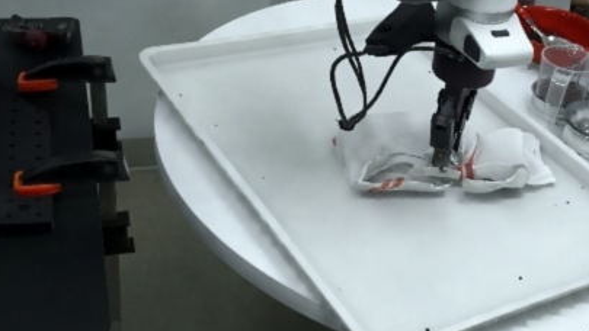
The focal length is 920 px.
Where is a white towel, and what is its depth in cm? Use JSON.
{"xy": [495, 167], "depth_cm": 115.4}
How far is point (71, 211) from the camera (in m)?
0.894
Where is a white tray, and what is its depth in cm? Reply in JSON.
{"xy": [358, 253], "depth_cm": 102.3}
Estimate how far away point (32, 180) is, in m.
0.885
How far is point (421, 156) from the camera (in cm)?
114.1
